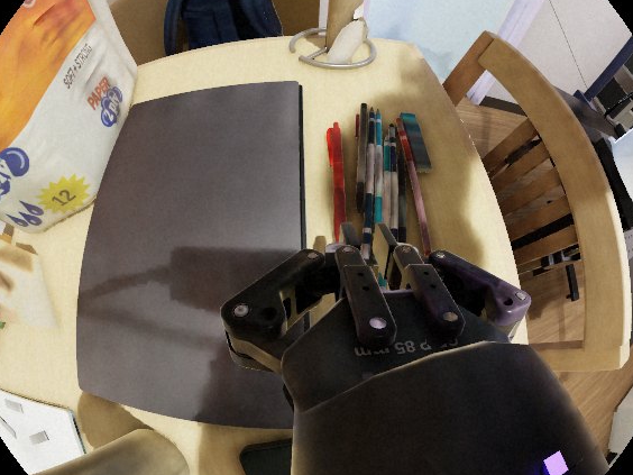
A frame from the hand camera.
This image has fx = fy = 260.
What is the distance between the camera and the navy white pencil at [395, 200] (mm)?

Approximately 230 millimeters

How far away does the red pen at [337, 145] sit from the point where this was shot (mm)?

Approximately 244 millimeters

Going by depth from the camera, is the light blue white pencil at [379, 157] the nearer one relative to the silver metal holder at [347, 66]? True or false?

True

